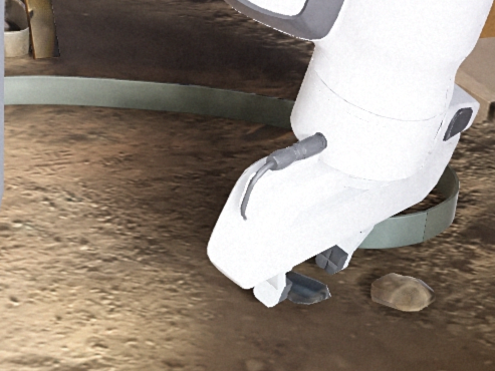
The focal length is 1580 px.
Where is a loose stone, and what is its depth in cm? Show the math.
Position in the image: (387, 293)
Endpoints: (371, 286), (435, 300)
Size in pixels = sqrt((435 - 371)^2 + (300 - 286)^2) = 66 px
Actual size ≈ 4.6 cm
Distance from the camera = focal length * actual size / size in pixels = 1580 * 4.6 / 66 = 110.1 cm
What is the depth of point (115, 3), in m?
1.525
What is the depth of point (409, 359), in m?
1.002
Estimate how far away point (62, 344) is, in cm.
99.3
